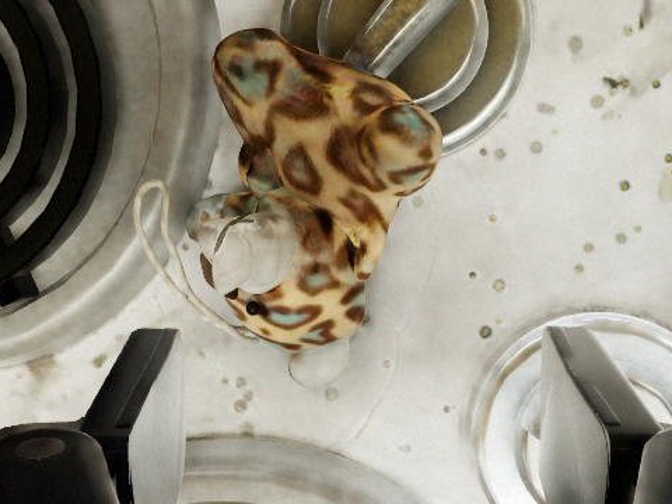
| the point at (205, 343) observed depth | 9.6 inches |
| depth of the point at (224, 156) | 9.5 inches |
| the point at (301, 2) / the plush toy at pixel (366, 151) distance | 2.0 inches |
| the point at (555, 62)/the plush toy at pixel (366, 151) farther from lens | The point at (555, 62) |
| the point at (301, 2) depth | 9.0 inches |
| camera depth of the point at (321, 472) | 9.1 inches |
